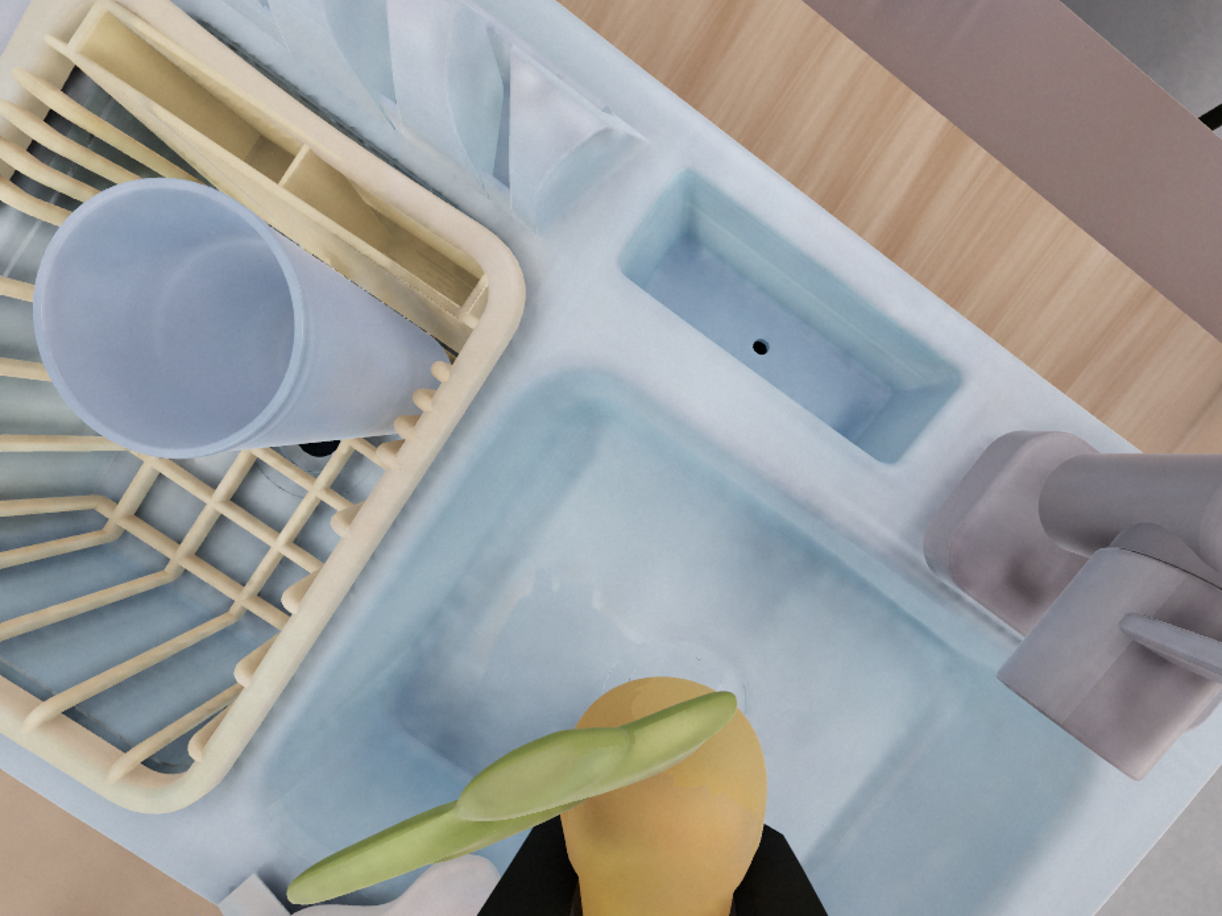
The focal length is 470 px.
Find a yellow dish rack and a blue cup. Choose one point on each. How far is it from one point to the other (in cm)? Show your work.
Yellow dish rack: at (323, 171), depth: about 12.0 cm
Blue cup: at (133, 305), depth: about 9.6 cm
Offset across the image: about 4.8 cm
Depth offset = 12.0 - 9.6 = 2.4 cm
Straight-line distance = sqrt(offset across the image^2 + depth offset^2) = sqrt(4.8^2 + 2.4^2) = 5.4 cm
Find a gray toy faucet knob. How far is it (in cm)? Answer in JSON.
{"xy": [1118, 647], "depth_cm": 8.1}
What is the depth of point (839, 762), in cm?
19.5
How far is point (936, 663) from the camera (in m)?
0.191
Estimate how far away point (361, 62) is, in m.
0.108
